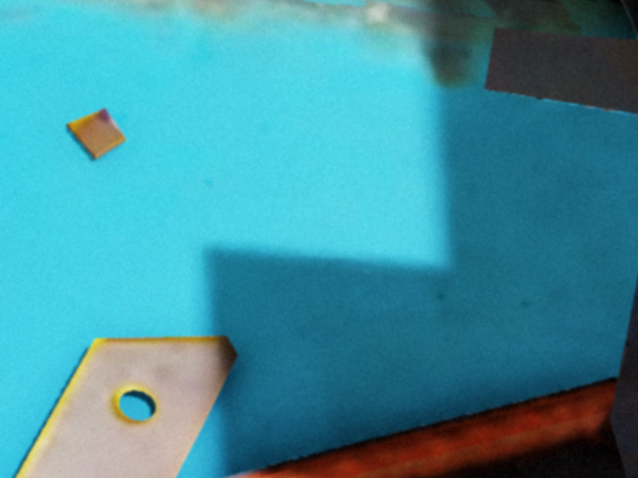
Quick one: depth of the small brown chip near column 104, row 136 (millimeters)? Answer: approximately 319 millimeters
Say how far the small brown chip near column 104, row 136 is from the point at column 369, row 352. Use millimeters. Answer: approximately 50 millimeters
Estimate the distance from the camera to the point at column 369, row 352. Use millimeters. Answer: approximately 301 millimeters
Depth of the point at column 598, row 138 from the viewer (millimeters)? Answer: approximately 329 millimeters
Tell me the distance between the camera and the point at column 438, row 62. Use millimeters. Answer: approximately 336 millimeters
Tell me the distance between the camera and the point at column 118, row 121. Use millimeters. Answer: approximately 324 millimeters
Report the depth value at the point at column 408, row 172. Use millimeters. Answer: approximately 322 millimeters
